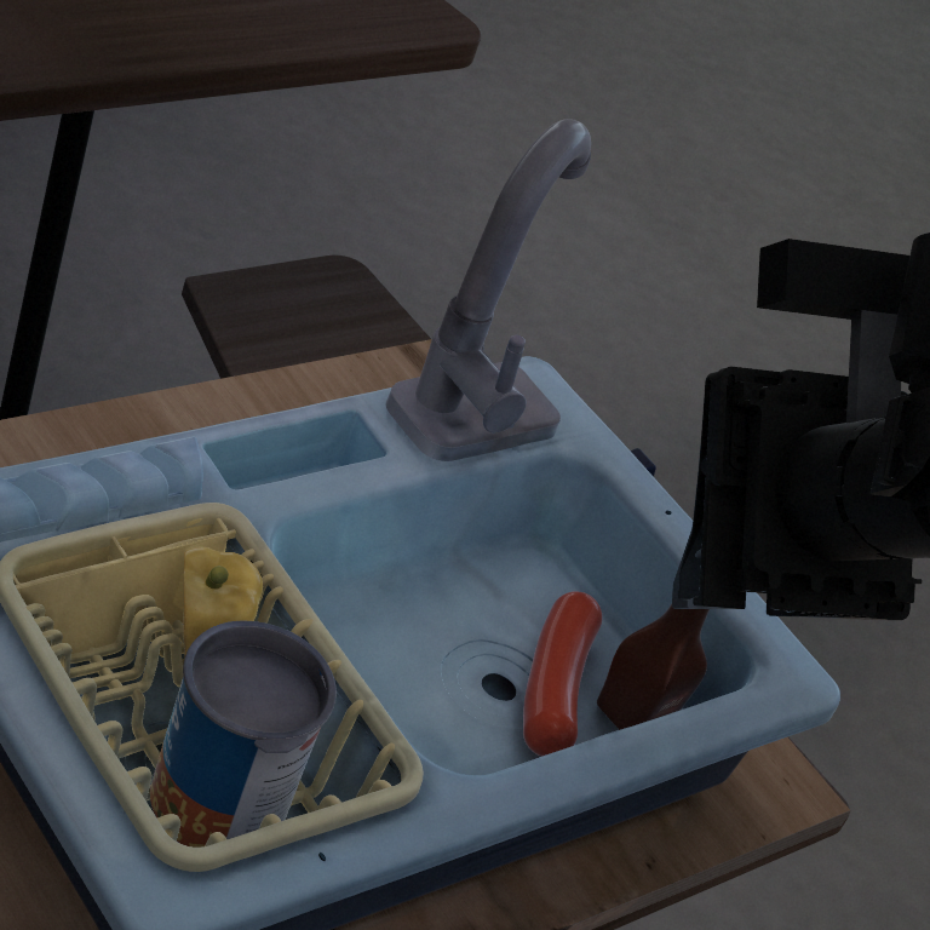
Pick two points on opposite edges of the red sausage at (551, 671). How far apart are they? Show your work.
Real size ≈ 2.5 cm
Endpoints: (531, 667), (581, 678)
Apparent size = √((581 - 531)² + (678 - 667)²) = 51 px
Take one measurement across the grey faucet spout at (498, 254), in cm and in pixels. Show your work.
Real size ≈ 12.9 cm
Endpoints: (445, 346), (578, 121)
Apparent size = √((578 - 445)² + (346 - 121)²) = 261 px
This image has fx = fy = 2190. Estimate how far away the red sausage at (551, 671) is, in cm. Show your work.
Depth = focal length × real size / apparent size = 2190 × 2.5 / 51 = 107.4 cm
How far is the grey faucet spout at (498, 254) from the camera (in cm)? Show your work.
Depth = focal length × real size / apparent size = 2190 × 12.9 / 261 = 108.2 cm
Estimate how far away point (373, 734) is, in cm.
96.2
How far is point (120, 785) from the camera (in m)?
0.886
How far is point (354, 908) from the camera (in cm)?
96.5
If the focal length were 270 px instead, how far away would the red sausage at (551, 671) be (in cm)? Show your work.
Depth = focal length × real size / apparent size = 270 × 2.5 / 51 = 13.2 cm
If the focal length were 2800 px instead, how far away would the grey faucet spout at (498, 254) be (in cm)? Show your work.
Depth = focal length × real size / apparent size = 2800 × 12.9 / 261 = 138.4 cm
